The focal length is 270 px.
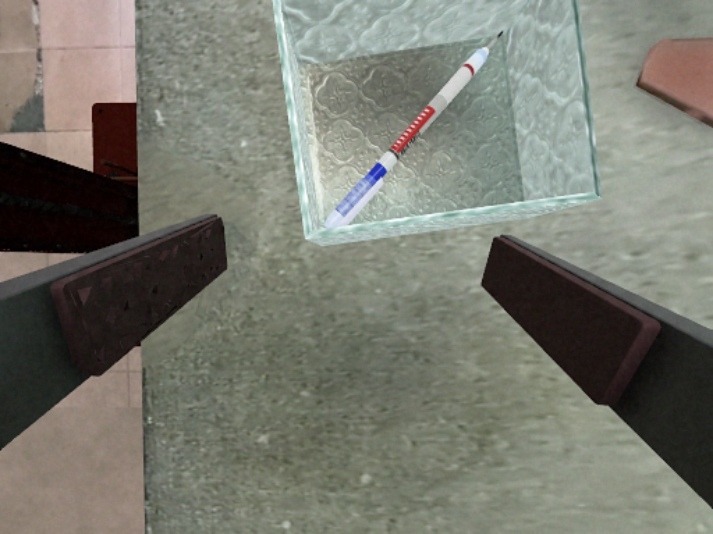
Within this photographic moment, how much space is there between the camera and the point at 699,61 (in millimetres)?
180

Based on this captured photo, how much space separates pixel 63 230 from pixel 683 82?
0.75 meters

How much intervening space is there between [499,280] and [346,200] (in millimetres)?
118

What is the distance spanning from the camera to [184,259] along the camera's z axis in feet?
0.24

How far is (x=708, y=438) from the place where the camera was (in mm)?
38

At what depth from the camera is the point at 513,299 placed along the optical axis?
8.1 centimetres

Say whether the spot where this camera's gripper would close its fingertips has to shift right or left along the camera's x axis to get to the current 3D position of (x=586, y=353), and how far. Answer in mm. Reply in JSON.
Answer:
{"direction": "right", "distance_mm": 46}

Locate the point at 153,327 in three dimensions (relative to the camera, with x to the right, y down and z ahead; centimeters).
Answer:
(-4.8, 1.4, 6.3)

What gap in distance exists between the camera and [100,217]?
1.550 ft

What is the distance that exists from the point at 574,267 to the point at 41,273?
108 mm

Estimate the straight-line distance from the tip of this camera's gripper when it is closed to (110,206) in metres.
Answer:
0.65

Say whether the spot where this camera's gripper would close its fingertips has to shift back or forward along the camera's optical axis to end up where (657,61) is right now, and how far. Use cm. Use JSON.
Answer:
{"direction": "forward", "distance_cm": 8.4}

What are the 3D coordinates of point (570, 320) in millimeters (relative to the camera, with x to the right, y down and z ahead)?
(47, 12, 59)

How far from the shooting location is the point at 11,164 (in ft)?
1.21

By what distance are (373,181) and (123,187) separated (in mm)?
569

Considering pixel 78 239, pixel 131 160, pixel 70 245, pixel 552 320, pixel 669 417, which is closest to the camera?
pixel 669 417

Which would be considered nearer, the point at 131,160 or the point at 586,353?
the point at 586,353

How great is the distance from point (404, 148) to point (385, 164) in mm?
18

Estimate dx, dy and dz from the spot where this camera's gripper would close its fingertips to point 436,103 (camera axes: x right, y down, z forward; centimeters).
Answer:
(5.3, -10.4, 8.2)

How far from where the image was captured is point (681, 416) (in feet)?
0.14

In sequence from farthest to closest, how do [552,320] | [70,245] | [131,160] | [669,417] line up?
1. [131,160]
2. [70,245]
3. [552,320]
4. [669,417]

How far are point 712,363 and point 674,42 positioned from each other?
0.893ft

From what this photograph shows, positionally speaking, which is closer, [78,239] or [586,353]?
[586,353]

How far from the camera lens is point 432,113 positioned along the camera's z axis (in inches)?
7.05

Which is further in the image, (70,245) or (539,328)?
(70,245)

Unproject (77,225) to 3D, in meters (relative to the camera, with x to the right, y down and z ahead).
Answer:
(-0.481, -0.071, 0.461)

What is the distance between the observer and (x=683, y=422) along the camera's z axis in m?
0.04
